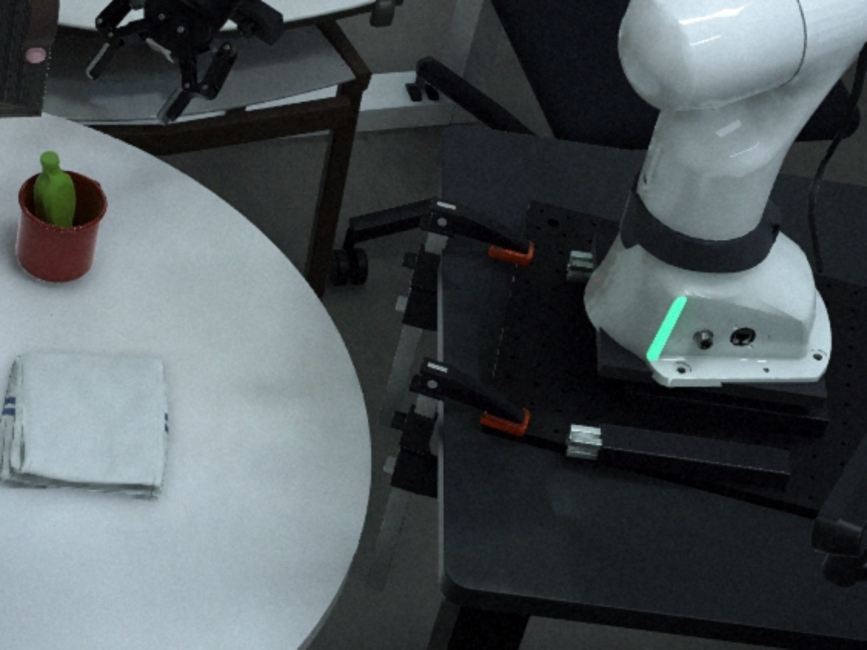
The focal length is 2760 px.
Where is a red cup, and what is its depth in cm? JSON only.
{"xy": [54, 265], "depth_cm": 274.5}
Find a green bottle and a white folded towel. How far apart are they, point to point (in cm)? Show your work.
Green bottle: at (59, 184), depth ≈ 273.1 cm
White folded towel: at (117, 416), depth ≈ 263.1 cm
Offset across the image ≈ 23.5 cm
Depth offset = 273.1 - 263.1 = 10.0 cm
Total distance = √(offset across the image² + depth offset²) = √(23.5² + 10.0²) = 25.5 cm
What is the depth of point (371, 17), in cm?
345.9
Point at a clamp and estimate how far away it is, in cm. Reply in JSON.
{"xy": [416, 438], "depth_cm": 244.6}
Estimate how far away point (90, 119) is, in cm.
342.9
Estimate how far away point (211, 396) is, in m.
2.698
